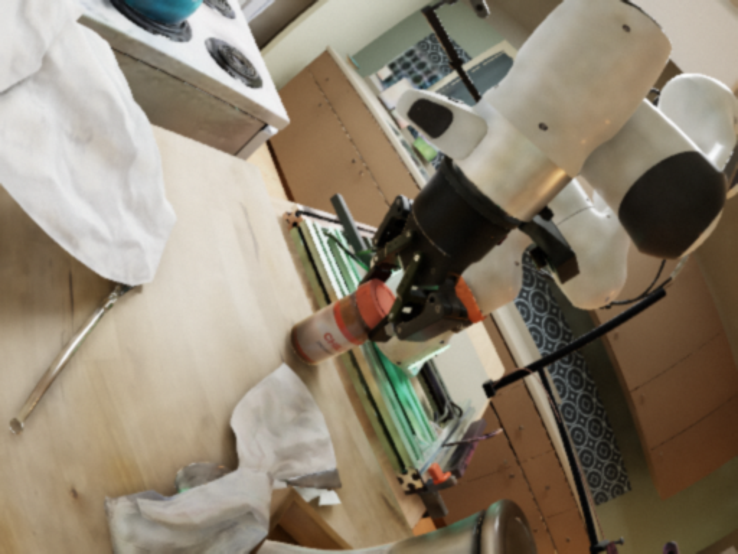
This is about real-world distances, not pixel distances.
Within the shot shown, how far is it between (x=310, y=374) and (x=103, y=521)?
10.55 inches

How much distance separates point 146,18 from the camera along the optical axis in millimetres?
392

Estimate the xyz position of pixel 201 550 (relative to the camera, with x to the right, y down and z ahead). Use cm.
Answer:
(-9.7, 15.7, 13.9)

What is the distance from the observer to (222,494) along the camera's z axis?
16.4cm

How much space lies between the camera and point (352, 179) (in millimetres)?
2211

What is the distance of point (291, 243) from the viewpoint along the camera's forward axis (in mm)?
584

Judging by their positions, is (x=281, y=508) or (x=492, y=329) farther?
(x=492, y=329)

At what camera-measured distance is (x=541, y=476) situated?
1544mm

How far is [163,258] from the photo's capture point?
0.28 m

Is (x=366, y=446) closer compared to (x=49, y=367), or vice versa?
(x=49, y=367)

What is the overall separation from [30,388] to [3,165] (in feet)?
0.44

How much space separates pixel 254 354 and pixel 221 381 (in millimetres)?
54

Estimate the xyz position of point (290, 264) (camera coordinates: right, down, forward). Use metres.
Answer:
(-0.105, -0.016, 0.455)

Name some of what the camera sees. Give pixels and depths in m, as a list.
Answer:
- small white cloth [283, 450]: 0.279 m
- red lidded jar [333, 339]: 0.345 m
- metal utensil [23, 414]: 0.118 m

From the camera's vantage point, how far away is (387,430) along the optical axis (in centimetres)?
49.9

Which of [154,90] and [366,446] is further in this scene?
[154,90]

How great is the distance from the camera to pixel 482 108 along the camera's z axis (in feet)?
0.66

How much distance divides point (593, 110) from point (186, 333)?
0.34 m
